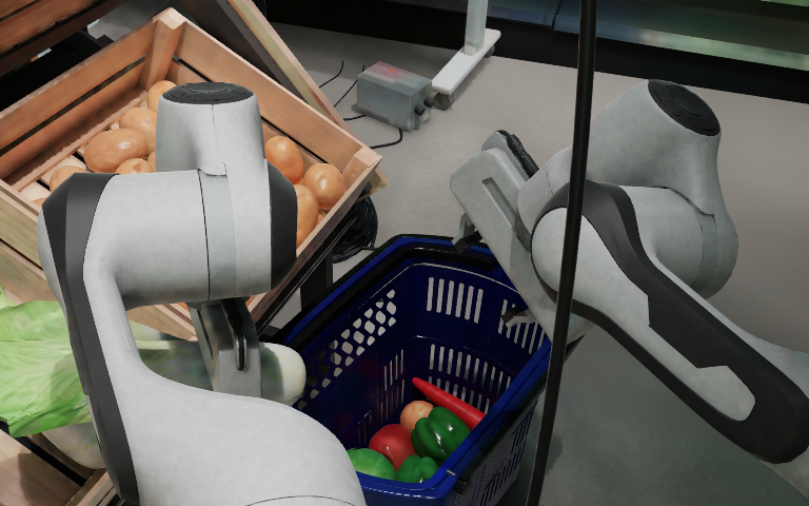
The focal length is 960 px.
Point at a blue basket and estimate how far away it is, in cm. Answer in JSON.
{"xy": [347, 396], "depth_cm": 141.6}
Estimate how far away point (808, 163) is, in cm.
233.6
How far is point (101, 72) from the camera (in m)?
1.273
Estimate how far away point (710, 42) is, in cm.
255.7
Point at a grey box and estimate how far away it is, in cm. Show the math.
Position in the image: (387, 99)
Edge pixels: (357, 83), (430, 110)
Span in the image = √((430 − 357)² + (110 − 83)²) = 78 px
Actual span ≈ 19.8 cm
Depth = focal length × actual span / span in the image = 960 × 19.8 / 78 = 243.7 cm
